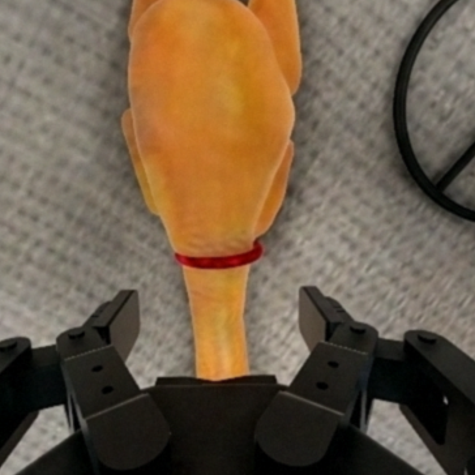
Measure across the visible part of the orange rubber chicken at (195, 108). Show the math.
True size ≈ 6.7 cm
Opposite edges: (130, 104), (294, 116)
Size in the image = √((294 − 130)² + (116 − 104)²) = 164 px
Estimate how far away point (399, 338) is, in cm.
18.7
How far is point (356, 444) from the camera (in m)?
0.062
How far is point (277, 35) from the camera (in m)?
0.135
